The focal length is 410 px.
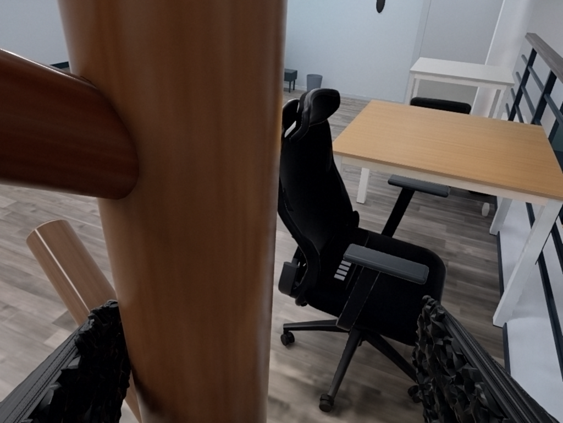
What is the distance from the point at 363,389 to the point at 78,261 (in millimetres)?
1736

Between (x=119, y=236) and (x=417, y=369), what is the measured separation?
0.079 metres

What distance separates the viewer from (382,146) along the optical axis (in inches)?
77.96

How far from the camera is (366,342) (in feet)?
6.185

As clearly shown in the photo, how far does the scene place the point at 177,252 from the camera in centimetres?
6.4

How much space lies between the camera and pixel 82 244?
0.151 metres

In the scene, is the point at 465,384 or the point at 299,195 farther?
the point at 299,195

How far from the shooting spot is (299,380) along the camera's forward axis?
5.557 ft

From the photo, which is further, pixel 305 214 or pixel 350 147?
pixel 350 147

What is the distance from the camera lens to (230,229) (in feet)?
0.213

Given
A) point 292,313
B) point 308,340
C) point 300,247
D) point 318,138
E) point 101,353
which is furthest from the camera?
point 292,313

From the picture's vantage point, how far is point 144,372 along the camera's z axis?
82mm

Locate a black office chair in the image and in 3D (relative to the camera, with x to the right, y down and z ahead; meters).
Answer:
(354,262), at (0.218, 0.151, 1.211)

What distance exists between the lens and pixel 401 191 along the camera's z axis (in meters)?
1.703

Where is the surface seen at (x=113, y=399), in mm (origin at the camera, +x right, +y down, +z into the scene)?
(-39, 43, 94)

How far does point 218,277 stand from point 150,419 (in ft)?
0.152

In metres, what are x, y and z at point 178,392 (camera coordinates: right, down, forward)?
(-0.021, 0.036, 0.081)

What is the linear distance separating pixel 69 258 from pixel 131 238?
0.309ft
